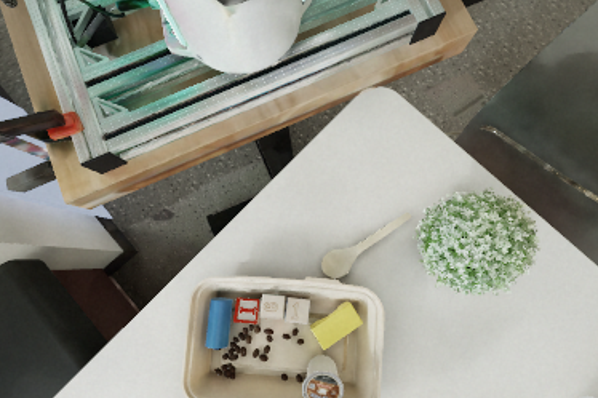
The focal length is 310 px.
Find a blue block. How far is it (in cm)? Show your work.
Location: (219, 314)
Endpoints: (216, 348), (221, 297)
Apparent span = √((221 - 216)² + (348 - 297)²) = 51 px
Actual span ≈ 6.3 cm
Distance = focal length × actual span / apparent span = 310 × 6.3 / 51 = 38.3 cm
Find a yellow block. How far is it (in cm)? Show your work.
Location: (341, 328)
Endpoints: (316, 338), (355, 311)
Apparent span = √((355 - 316)² + (338 - 311)²) = 47 px
Actual span ≈ 5.8 cm
Distance = focal length × actual span / apparent span = 310 × 5.8 / 47 = 38.3 cm
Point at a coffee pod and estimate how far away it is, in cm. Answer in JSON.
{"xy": [330, 392], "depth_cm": 36.4}
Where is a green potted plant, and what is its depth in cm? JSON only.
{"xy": [477, 253], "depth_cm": 31.5}
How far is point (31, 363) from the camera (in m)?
0.670
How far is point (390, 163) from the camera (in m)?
0.452
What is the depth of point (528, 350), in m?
0.415
